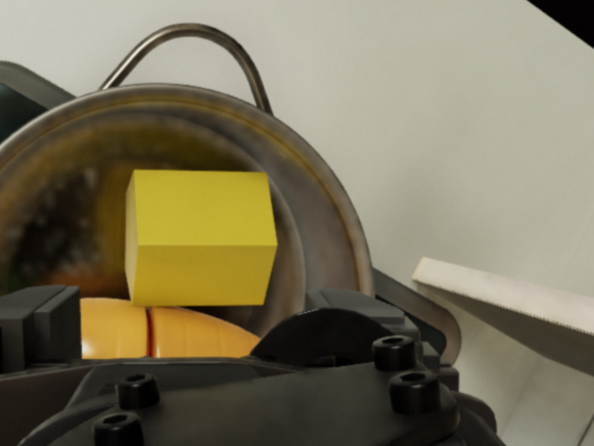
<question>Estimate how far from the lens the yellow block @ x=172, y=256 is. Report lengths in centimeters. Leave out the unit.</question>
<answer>24.6</answer>
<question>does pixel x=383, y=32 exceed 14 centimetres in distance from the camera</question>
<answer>Yes</answer>
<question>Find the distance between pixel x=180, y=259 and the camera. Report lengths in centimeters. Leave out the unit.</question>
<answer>24.8</answer>
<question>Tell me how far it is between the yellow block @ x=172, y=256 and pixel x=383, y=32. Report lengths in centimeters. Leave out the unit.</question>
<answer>11.6</answer>
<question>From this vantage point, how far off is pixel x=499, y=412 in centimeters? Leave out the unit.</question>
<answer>33.5</answer>
